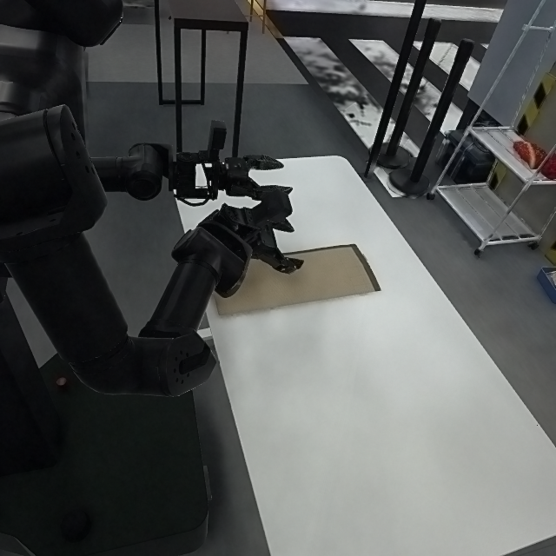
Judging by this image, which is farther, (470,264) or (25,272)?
(470,264)

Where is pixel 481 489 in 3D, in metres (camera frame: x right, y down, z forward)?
(0.364, 0.378, 0.839)

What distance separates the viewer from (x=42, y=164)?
0.43 meters

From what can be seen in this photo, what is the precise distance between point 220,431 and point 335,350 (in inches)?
33.27

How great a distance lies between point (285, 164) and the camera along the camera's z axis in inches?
59.52

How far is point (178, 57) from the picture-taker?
210.2 cm

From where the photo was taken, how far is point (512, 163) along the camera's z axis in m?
2.44

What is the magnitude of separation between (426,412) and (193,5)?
6.694 feet

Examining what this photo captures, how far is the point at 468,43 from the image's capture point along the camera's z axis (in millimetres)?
2416

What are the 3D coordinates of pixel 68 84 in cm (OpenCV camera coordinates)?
(-23.6, -21.7, 52.7)

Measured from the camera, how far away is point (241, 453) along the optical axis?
163.9 cm

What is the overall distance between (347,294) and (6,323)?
2.410ft

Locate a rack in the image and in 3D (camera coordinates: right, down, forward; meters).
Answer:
(502, 219), at (1.166, -0.305, 2.435)

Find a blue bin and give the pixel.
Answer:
[547, 286]

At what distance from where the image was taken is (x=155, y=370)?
593 millimetres

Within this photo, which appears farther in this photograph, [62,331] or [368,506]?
[368,506]

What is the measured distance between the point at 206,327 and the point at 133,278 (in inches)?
17.15

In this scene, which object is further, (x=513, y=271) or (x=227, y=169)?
(x=513, y=271)

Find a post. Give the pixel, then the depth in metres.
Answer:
(457,73), 2.533 metres

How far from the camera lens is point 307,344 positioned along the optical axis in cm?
101.7
